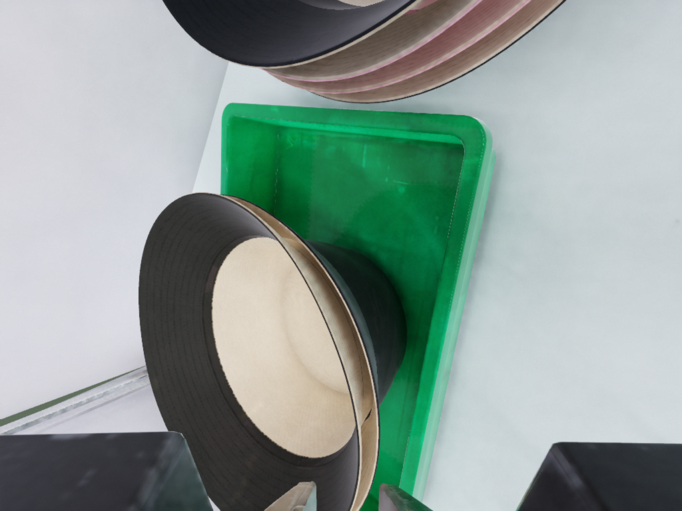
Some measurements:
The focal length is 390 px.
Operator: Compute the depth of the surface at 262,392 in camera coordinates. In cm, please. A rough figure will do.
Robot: 37 cm.
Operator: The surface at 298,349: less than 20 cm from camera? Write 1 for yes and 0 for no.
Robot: 0
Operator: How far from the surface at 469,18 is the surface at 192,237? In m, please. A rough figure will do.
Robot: 0.24 m.
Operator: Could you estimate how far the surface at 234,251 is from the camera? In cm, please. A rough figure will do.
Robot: 33 cm.
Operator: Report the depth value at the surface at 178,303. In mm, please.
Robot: 350 mm.
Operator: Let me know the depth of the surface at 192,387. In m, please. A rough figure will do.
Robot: 0.36 m.
